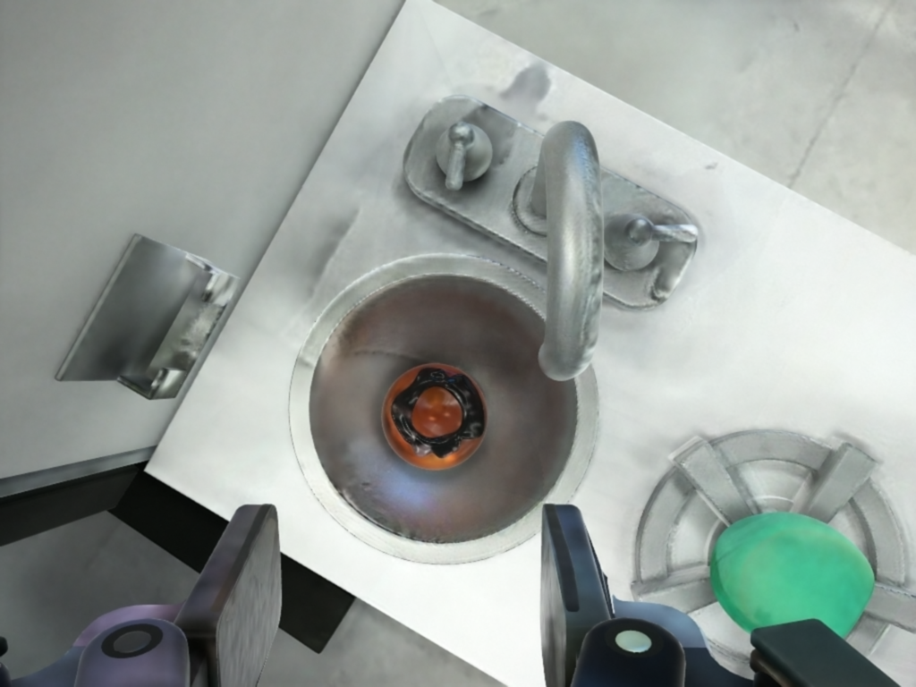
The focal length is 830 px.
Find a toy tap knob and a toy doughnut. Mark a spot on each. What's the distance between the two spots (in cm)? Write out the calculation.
Toy tap knob: at (637, 250), depth ≈ 39.2 cm
Toy doughnut: at (423, 410), depth ≈ 46.8 cm
Offset across the image ≈ 13.2 cm
Depth offset = 46.8 - 39.2 = 7.6 cm
Distance = √(offset across the image² + depth offset²) = √(13.2² + 7.6²) = 15.2 cm
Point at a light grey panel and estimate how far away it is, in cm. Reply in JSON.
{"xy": [97, 466], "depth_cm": 39.4}
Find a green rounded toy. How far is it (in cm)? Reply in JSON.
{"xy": [760, 555], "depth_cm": 36.6}
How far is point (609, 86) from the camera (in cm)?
88.8
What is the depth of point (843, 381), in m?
0.43
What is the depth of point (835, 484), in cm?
40.5
